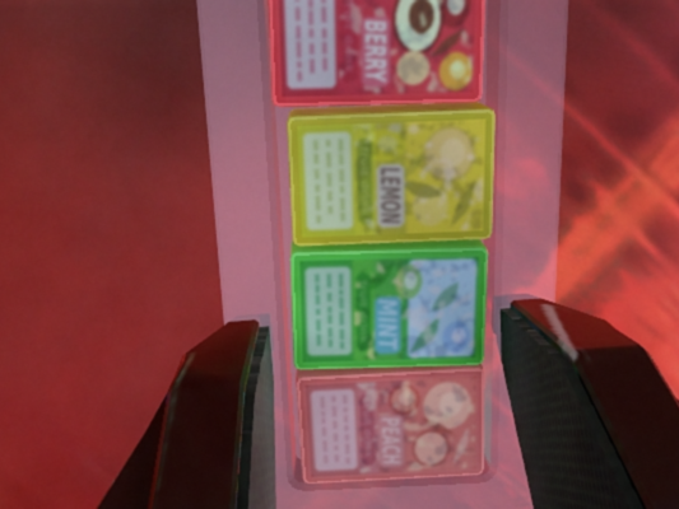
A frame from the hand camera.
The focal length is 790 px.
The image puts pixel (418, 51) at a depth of 9.3 cm.
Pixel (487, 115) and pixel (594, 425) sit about 4.1 cm from each other.
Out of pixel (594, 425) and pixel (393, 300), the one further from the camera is pixel (393, 300).
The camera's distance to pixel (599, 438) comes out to 6.9 cm.
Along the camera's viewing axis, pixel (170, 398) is 7.5 cm out.
